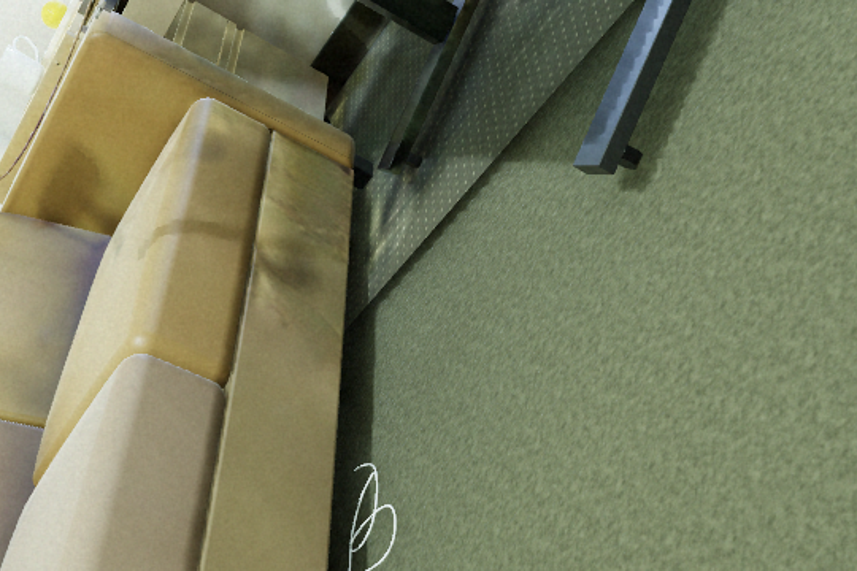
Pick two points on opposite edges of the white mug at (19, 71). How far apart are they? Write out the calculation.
Real size ≈ 12.5 cm
Opposite edges: (11, 88), (34, 43)
Size in pixels = √((34 − 11)² + (88 − 43)²) = 51 px
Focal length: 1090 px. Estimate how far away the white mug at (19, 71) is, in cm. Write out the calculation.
Depth = focal length × real size / size in pixels = 1090 × 12.5 / 51 = 267.2 cm
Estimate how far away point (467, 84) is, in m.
2.191
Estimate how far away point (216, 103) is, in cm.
226.8
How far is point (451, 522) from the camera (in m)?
1.565
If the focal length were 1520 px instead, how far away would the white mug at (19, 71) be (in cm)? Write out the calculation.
Depth = focal length × real size / size in pixels = 1520 × 12.5 / 51 = 372.5 cm
